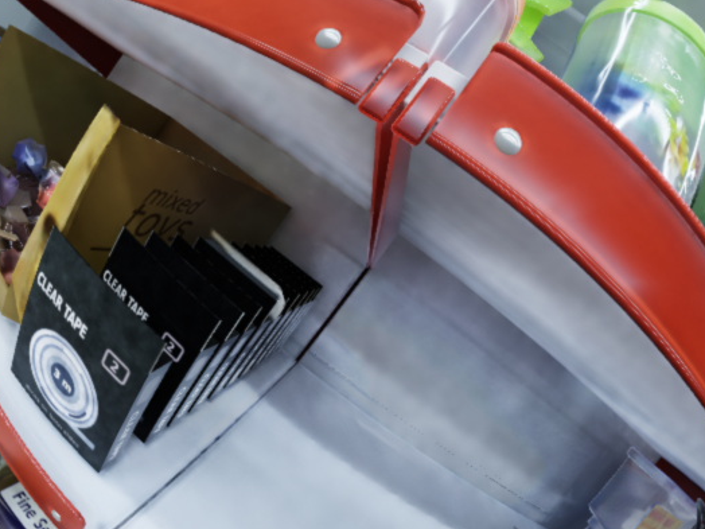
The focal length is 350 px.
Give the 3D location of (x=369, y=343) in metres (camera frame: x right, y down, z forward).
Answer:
(0.031, 0.143, 0.622)

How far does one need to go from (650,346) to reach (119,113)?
0.753 metres

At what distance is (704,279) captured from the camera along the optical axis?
8.9cm

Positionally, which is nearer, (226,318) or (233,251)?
(226,318)

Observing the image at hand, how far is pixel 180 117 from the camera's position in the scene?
669 mm

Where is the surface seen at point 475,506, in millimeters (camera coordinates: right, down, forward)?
(236, 445, 516)

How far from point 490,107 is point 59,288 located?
0.257m

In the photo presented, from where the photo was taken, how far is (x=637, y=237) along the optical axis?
0.094 metres

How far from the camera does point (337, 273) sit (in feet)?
2.062

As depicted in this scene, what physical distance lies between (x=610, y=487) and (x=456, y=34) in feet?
2.512

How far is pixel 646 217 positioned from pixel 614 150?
0.026m

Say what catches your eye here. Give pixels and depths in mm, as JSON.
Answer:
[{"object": "clear box", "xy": [631, 505], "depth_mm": 366}]

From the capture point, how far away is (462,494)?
534 mm

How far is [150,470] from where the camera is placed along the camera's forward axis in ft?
0.733

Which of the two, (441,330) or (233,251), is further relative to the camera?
(441,330)

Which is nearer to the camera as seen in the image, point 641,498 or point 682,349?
point 682,349

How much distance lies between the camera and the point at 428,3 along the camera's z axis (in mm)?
130

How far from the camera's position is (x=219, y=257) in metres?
0.362
